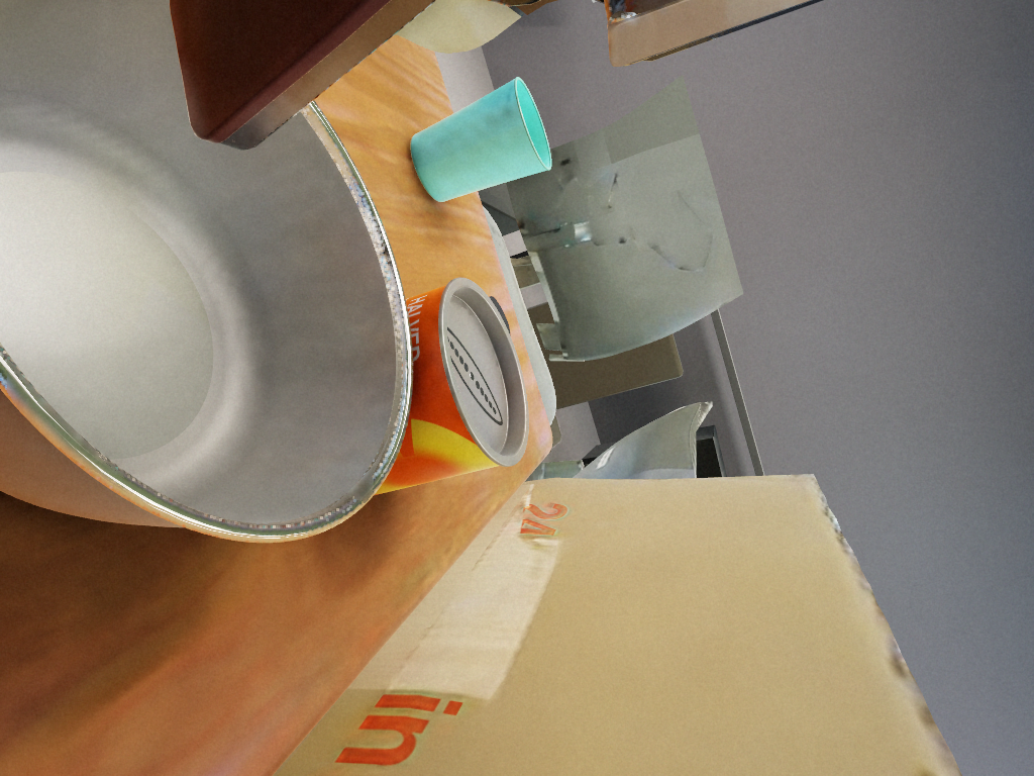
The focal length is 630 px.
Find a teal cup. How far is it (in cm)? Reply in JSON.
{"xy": [449, 161], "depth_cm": 33.6}
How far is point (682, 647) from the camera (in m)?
0.242
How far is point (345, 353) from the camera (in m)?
0.183
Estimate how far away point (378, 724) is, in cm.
21.5
